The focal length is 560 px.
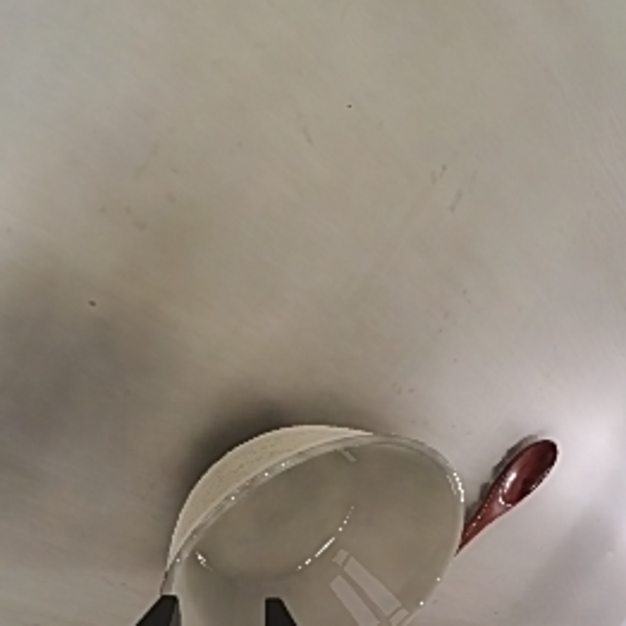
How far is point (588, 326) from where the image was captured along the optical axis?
1.019 ft

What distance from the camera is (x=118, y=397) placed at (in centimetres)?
19.1

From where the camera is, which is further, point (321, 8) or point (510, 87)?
point (510, 87)

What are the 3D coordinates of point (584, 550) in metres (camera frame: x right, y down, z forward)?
(0.239, 0.201, 0.416)

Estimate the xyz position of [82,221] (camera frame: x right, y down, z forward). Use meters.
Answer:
(-0.074, -0.030, 0.168)

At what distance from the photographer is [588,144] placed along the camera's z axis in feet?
0.877

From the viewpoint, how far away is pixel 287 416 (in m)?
0.228

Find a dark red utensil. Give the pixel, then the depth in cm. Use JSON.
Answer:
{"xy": [512, 479], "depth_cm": 31.1}

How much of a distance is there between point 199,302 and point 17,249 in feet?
0.217

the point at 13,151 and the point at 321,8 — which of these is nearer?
the point at 13,151

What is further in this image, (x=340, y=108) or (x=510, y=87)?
(x=510, y=87)

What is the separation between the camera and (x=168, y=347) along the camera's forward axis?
195 millimetres

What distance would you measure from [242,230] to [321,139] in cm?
4.5

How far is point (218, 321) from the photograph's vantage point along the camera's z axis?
0.201 metres

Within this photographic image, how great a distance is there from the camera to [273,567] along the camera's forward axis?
0.238 meters

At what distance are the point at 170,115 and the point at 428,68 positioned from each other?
0.352ft

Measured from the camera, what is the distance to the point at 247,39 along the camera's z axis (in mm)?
175

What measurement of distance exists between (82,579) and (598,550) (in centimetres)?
43.8
